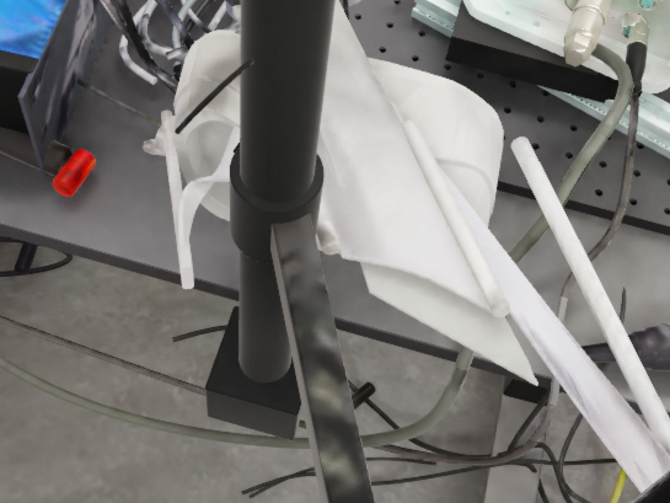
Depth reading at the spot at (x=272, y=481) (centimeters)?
Around 134.8 centimeters
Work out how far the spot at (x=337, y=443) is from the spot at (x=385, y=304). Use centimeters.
Around 27.3 centimeters
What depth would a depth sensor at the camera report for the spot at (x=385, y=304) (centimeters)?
Around 66.4 centimeters
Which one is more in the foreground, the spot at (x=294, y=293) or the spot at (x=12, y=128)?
The spot at (x=294, y=293)
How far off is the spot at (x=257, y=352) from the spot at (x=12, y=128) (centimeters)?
Around 23.6 centimeters
